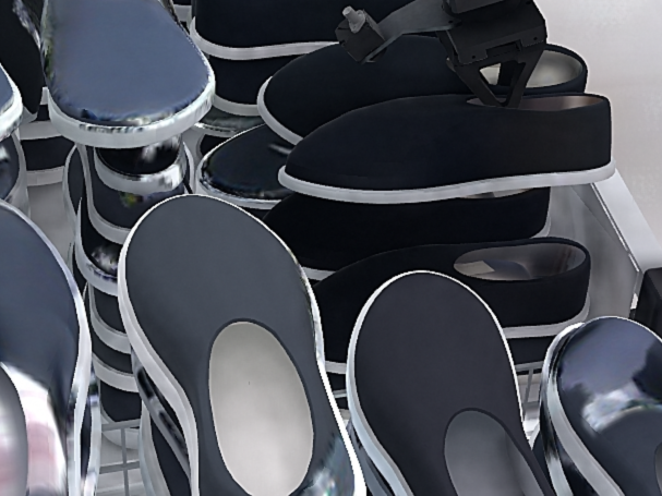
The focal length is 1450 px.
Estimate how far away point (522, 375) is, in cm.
118.7
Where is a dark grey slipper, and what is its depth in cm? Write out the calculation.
Pixel: (182, 302)
Edge pixels: (150, 378), (321, 332)
Size in pixels = sqrt((321 - 150)**2 + (378 - 332)**2) = 177 px
Actual size ~ 8.9 cm
Distance = focal length * actual size / size in pixels = 1450 * 8.9 / 177 = 72.9 cm
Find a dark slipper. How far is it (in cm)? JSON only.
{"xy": [621, 404], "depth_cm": 87.4}
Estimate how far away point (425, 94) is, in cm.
107.1
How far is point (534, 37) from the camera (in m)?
1.008
